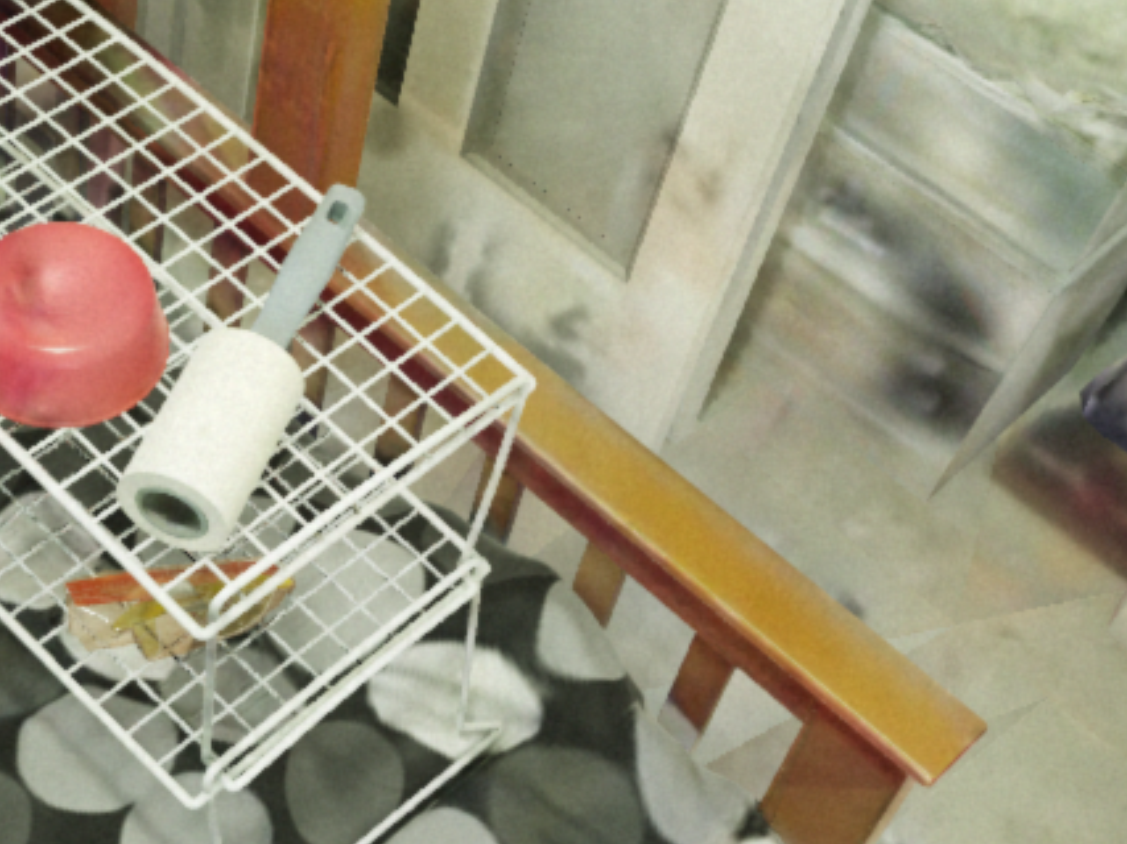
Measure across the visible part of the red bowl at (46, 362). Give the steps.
Real span ≈ 11.4 cm
Opposite edges: (60, 221), (60, 429)
Span in the image = 429 - 221 = 208 px
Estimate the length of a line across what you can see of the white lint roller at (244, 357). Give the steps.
Real span ≈ 5.9 cm
Opposite edges: (203, 336), (303, 388)
Span in the image = sqrt((303 - 203)^2 + (388 - 336)^2) = 113 px
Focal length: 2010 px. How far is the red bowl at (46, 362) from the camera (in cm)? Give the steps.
Depth = focal length * real span / span in the image = 2010 * 11.4 / 208 = 110.2 cm
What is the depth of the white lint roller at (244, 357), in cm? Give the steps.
Depth = focal length * real span / span in the image = 2010 * 5.9 / 113 = 104.9 cm
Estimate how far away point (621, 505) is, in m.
1.346
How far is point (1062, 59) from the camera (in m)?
2.092
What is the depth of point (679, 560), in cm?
132.1
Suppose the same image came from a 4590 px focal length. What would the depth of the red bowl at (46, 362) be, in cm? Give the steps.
Depth = focal length * real span / span in the image = 4590 * 11.4 / 208 = 251.6 cm
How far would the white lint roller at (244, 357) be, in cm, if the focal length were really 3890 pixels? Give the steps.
Depth = focal length * real span / span in the image = 3890 * 5.9 / 113 = 203.1 cm
